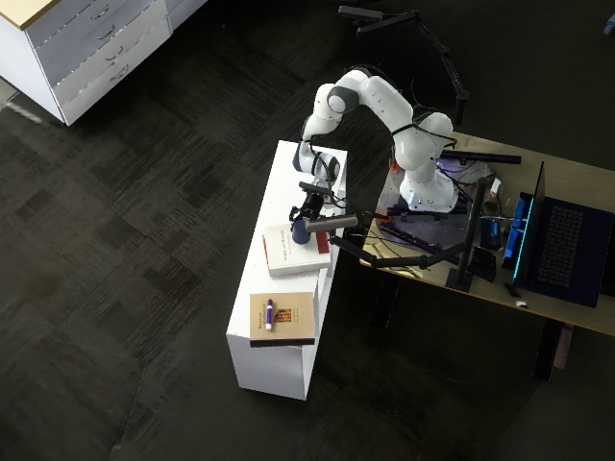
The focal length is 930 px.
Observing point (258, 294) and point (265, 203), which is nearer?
point (258, 294)

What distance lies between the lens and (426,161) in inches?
130.36

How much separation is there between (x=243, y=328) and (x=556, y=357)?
1403mm

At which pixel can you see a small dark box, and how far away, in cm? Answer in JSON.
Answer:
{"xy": [487, 232], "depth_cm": 352.5}

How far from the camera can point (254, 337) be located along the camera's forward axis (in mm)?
3469

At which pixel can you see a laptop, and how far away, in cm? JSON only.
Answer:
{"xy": [561, 269], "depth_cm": 337.1}

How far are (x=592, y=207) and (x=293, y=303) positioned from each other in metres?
1.173

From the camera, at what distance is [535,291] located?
10.975ft

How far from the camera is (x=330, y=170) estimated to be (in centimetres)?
361.7

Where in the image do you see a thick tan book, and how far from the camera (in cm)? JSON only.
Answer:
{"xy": [282, 331], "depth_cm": 347.9}

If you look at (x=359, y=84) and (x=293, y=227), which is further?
(x=293, y=227)

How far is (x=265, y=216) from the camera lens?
3.788 m

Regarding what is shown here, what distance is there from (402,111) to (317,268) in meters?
0.743

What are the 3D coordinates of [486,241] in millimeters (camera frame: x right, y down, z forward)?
(673, 42, 3508)

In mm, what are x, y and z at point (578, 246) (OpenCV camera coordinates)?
(991, 58, 3413)

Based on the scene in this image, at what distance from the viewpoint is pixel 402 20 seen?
3.797 m

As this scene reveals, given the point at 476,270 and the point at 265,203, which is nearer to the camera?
the point at 476,270

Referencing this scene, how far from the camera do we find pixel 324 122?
11.342ft

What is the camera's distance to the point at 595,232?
3.438 meters

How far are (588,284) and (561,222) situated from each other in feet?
0.860
